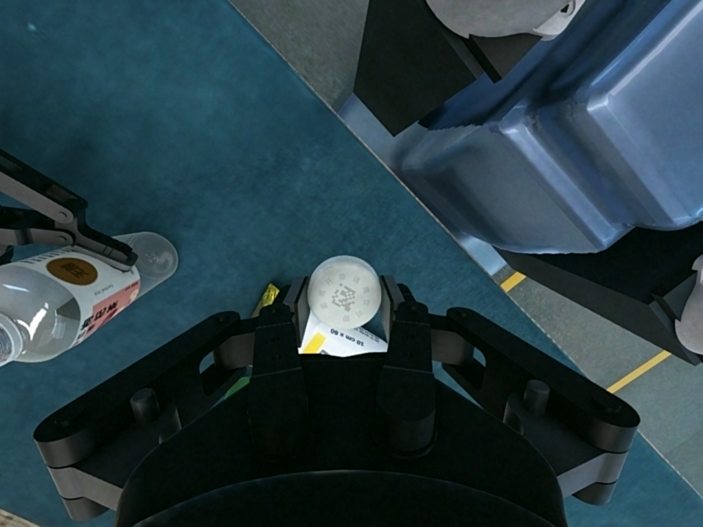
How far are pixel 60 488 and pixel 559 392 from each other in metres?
0.12

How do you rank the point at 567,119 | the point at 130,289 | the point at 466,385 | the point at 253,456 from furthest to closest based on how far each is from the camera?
the point at 567,119 > the point at 130,289 > the point at 466,385 > the point at 253,456

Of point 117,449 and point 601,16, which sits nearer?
point 117,449

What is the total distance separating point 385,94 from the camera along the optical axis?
507 millimetres

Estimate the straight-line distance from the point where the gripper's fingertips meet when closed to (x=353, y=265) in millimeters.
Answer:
20

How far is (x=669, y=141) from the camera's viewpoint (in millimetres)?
273

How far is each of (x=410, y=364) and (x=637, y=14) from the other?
40.9 cm

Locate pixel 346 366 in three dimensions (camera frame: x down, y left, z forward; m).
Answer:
(0.030, 0.001, 0.081)

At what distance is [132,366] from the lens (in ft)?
0.26

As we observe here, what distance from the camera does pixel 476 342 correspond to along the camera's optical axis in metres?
0.10

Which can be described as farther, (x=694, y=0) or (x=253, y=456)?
(x=694, y=0)

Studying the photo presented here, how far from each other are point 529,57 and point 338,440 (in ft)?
1.69

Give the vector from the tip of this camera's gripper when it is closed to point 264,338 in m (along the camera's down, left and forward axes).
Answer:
(0.005, 0.022, -0.070)

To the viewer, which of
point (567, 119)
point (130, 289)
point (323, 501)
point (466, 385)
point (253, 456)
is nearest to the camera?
point (323, 501)

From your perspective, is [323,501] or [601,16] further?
[601,16]

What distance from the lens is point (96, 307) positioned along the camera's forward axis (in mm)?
203

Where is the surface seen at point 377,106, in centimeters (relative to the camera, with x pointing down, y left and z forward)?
(-33.3, -5.6, 59.9)

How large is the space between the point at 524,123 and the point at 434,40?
14.3 centimetres

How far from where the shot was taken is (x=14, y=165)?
186 millimetres

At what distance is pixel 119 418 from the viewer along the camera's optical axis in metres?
0.07

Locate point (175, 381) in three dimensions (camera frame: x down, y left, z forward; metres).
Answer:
(0.034, 0.051, 0.082)

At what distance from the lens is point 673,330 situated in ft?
1.24

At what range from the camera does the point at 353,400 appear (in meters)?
0.07

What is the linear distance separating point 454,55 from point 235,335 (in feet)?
1.06

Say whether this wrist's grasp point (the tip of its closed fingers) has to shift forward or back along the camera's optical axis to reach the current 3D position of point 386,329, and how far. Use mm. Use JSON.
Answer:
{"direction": "back", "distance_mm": 22}

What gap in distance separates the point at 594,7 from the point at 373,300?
0.43 meters

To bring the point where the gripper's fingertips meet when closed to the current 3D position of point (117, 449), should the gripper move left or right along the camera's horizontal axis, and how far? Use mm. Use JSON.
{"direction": "left", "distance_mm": 50}
